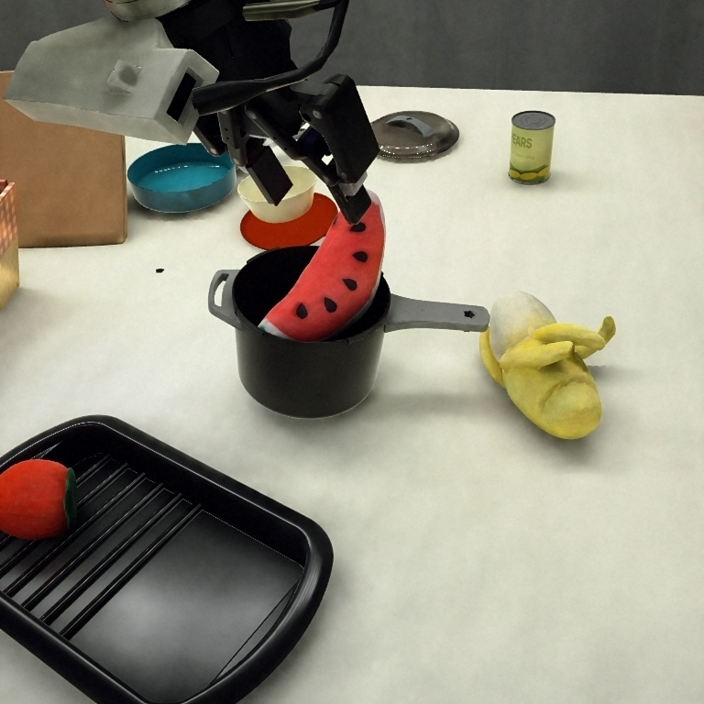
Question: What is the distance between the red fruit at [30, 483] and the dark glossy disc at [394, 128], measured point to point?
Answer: approximately 600 mm

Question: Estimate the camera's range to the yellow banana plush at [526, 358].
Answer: approximately 570 mm

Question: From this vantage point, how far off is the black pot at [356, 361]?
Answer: approximately 577 mm

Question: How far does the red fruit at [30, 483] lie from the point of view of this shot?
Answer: approximately 521 mm

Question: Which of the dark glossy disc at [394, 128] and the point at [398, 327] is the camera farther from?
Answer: the dark glossy disc at [394, 128]

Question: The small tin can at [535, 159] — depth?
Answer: approximately 841 mm

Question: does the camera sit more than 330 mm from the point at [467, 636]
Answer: yep

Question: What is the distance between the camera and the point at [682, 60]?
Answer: approximately 1501 mm

